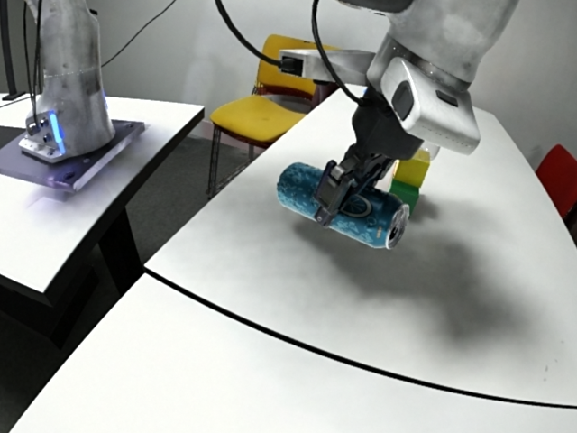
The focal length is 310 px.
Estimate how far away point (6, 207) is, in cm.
33.7
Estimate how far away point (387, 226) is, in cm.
31.3
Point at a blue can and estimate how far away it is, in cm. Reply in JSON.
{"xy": [361, 221], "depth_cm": 32.5}
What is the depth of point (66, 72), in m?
0.367
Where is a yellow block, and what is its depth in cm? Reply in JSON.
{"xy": [413, 175], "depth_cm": 48.5}
